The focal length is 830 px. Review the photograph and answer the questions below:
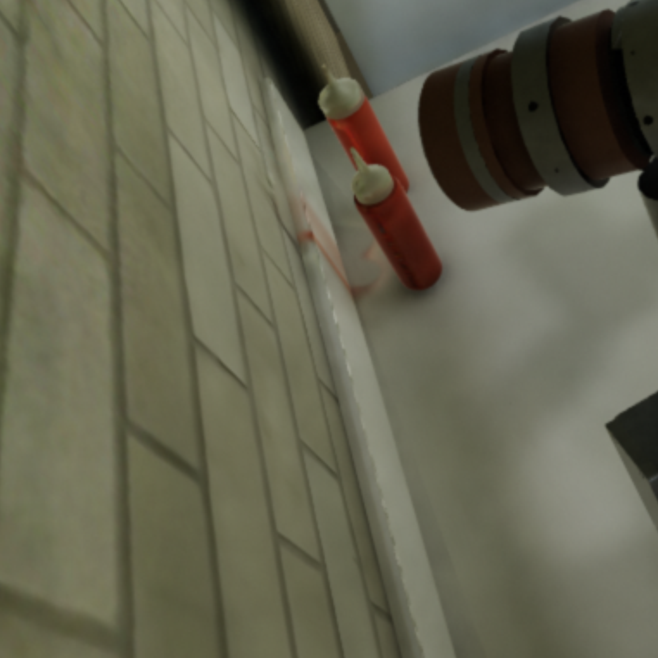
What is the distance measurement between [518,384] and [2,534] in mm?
598

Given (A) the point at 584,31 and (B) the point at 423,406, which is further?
(B) the point at 423,406

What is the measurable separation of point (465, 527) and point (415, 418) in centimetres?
13.3

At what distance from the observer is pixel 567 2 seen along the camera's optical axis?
1.19 m

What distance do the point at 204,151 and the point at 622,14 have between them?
1.638ft

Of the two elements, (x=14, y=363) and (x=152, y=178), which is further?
(x=152, y=178)

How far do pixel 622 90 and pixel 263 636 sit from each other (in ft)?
1.01

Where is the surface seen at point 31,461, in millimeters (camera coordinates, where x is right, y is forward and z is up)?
(-105, 318, -48)

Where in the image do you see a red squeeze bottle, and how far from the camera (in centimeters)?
(403, 249), 87.5 centimeters

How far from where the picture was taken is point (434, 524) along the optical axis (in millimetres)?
765

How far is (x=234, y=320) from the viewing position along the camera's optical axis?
0.60 m

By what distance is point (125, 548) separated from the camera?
1.136 ft

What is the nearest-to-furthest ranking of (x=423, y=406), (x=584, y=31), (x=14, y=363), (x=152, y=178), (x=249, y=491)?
(x=584, y=31), (x=14, y=363), (x=249, y=491), (x=152, y=178), (x=423, y=406)

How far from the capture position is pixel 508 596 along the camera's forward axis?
0.69 meters

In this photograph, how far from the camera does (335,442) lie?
0.70 m

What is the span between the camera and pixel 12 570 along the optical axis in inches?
11.14

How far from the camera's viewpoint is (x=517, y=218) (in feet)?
3.06

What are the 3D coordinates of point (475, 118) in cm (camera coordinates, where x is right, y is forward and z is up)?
(5.2, 29.2, 7.4)
